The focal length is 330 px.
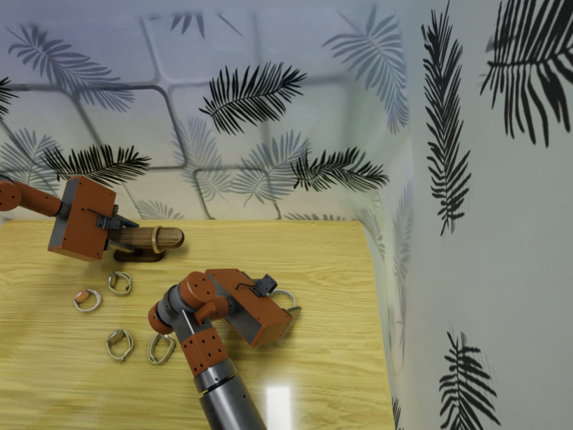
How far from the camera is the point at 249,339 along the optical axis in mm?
527

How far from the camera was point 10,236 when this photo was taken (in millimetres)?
878

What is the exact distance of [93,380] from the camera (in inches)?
24.18

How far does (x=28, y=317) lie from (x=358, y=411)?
723 mm

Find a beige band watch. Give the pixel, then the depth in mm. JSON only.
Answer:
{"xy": [150, 347], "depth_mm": 642}

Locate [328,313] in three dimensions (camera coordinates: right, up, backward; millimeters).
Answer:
(88, -209, -701)

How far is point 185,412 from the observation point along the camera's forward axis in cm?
57.3

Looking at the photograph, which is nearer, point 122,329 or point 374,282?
point 122,329

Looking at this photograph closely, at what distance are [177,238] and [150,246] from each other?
6.6 centimetres

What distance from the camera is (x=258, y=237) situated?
85.1 cm

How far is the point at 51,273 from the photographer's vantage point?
79.1 centimetres

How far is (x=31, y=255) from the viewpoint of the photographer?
831 mm

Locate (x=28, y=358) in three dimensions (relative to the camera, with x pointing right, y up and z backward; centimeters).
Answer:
(-52.8, -29.5, -64.6)

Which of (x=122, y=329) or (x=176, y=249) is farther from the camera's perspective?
(x=176, y=249)

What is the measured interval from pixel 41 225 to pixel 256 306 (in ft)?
2.405

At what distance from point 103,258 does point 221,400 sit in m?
0.603

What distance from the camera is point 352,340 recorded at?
2.162 feet
